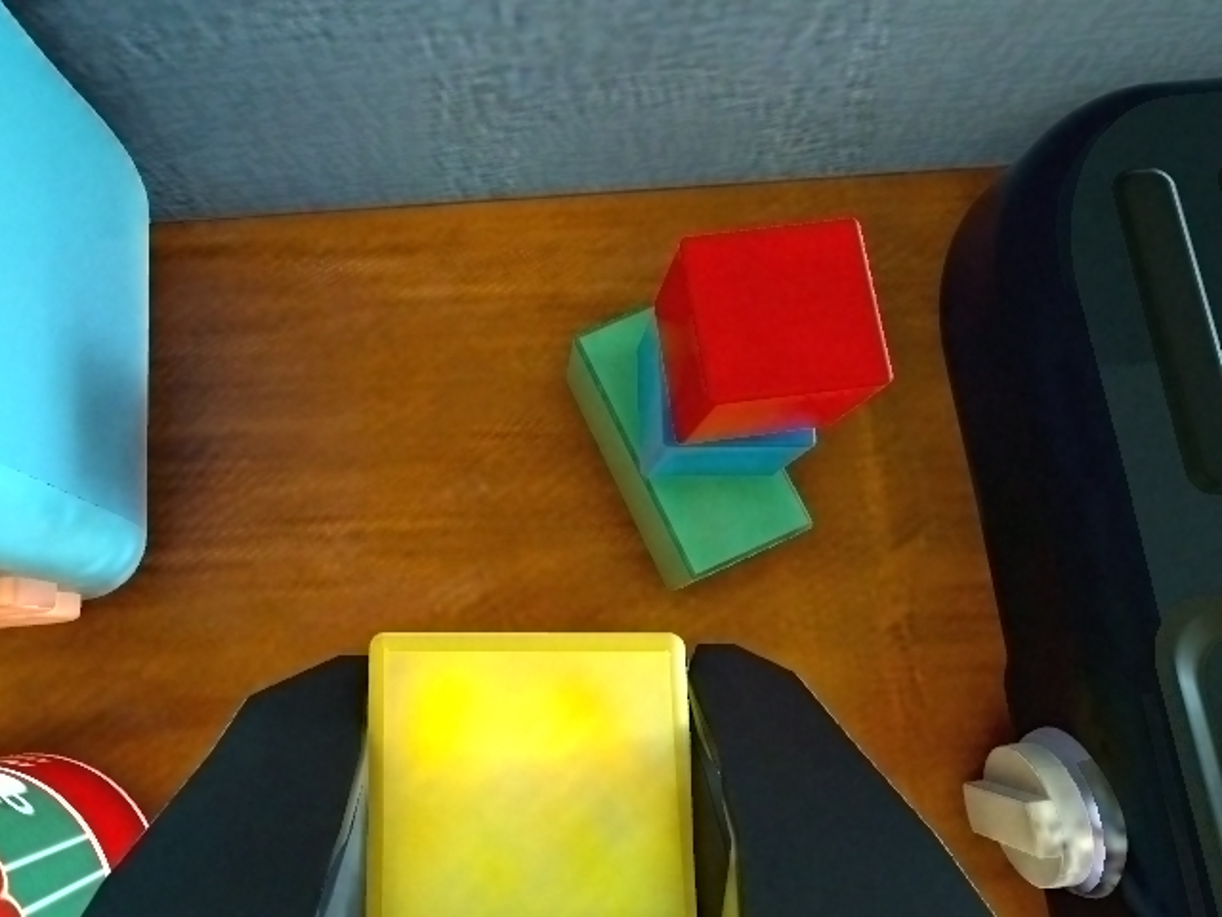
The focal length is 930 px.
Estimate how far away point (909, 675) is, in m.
0.224
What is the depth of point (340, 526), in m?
0.233
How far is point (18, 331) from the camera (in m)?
0.148
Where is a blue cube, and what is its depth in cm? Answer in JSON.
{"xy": [703, 463], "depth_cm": 19.1}
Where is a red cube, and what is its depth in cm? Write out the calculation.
Location: (749, 373)
Endpoints: (660, 343), (879, 316)
Span in pixels = sqrt((879 - 660)^2 + (343 - 316)^2) = 221 px
True span ≈ 3.8 cm
Distance from the camera = focal length * true span / span in pixels = 930 * 3.8 / 221 = 16.0 cm
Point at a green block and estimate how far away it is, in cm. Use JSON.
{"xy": [716, 514], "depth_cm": 20.3}
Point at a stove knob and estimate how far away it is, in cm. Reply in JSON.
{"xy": [1043, 789], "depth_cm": 19.1}
